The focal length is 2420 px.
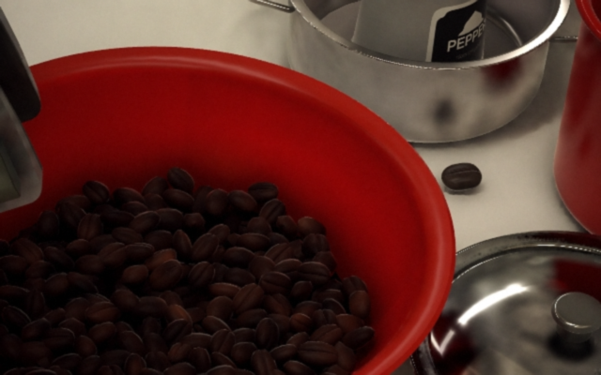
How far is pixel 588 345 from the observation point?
69.7 cm

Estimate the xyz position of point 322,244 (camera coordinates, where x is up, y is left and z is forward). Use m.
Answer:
(-0.017, -0.007, 0.731)

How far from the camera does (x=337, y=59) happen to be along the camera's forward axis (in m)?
0.796

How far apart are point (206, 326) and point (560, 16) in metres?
0.181

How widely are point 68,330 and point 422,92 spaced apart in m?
0.162

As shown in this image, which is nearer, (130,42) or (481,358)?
(481,358)

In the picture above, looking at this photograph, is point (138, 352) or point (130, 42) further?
point (130, 42)

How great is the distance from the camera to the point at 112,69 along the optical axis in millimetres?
743

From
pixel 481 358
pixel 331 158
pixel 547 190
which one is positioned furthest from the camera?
pixel 547 190

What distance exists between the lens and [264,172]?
75.3cm

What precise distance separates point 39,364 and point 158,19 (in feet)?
0.647

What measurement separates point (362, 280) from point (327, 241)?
17 mm

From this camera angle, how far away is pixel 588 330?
0.690 meters

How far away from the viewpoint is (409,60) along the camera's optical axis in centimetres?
78.1

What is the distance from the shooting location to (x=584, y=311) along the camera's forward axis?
2.276 feet

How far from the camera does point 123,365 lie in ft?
2.262

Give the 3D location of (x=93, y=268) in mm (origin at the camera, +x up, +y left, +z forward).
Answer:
(-24, 61, 715)

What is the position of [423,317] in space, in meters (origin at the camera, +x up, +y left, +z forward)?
(-0.036, -0.034, 0.668)

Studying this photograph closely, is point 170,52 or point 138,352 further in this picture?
point 170,52

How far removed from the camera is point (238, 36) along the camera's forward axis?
848 mm

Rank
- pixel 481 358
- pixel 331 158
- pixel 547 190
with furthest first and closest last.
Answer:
pixel 547 190, pixel 331 158, pixel 481 358

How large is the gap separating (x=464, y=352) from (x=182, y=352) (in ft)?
0.265

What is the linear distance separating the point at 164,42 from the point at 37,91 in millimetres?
196
